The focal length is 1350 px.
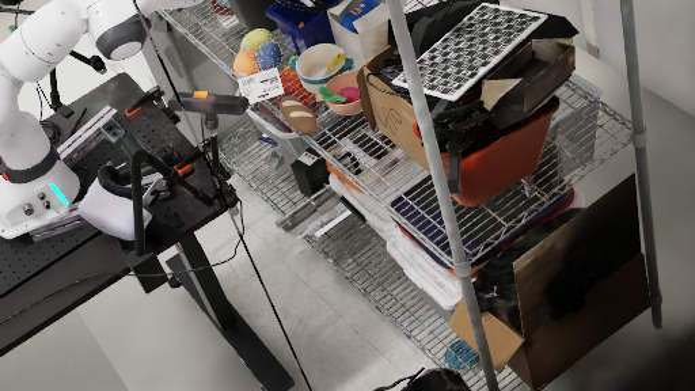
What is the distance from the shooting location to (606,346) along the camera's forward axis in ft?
11.52

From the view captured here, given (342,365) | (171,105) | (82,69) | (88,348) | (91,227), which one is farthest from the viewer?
(82,69)

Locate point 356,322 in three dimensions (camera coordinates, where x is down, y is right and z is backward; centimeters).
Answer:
(35.1, 2.4, -374.7)

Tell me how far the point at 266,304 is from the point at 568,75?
142.4 cm

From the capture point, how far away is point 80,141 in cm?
325.0

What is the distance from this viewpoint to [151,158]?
2.85 metres

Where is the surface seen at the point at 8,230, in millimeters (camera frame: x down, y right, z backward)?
(79, -772, -3089)

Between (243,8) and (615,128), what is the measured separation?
1.24 metres

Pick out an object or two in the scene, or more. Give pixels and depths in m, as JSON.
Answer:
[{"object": "virtual reality headset", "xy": [109, 211], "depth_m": 2.954}, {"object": "open container", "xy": [519, 110], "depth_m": 2.700}, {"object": "checkerboard calibration board", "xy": [445, 61], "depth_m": 2.831}]

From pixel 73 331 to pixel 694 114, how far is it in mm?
1922

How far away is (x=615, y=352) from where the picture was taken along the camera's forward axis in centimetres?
349.3

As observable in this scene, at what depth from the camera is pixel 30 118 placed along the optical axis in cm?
296.9

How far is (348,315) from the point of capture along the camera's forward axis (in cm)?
377.0

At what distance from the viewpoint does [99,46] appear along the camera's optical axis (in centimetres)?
276.6

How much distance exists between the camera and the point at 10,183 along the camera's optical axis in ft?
10.01

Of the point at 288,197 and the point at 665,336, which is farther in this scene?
the point at 288,197

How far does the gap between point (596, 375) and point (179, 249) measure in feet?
3.66

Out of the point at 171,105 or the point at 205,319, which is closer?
the point at 171,105
